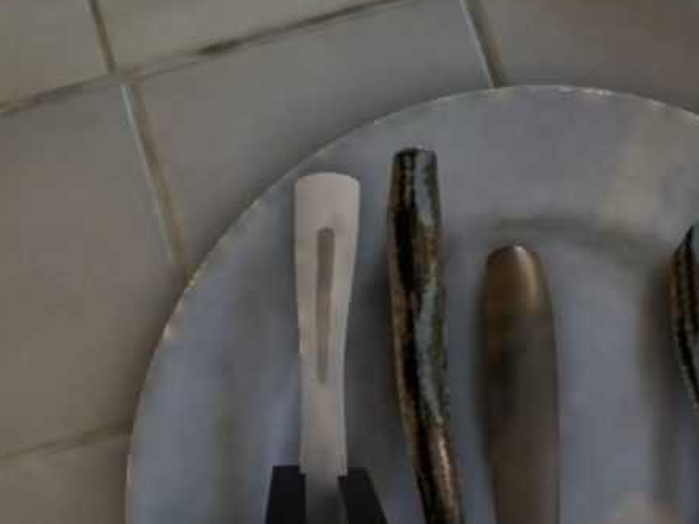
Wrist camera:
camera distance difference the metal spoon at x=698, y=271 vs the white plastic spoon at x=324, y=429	0.03 m
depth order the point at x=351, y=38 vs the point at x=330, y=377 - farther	the point at x=351, y=38
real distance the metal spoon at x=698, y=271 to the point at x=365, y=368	0.09 m
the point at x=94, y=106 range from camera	0.14 m
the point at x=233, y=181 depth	0.15 m
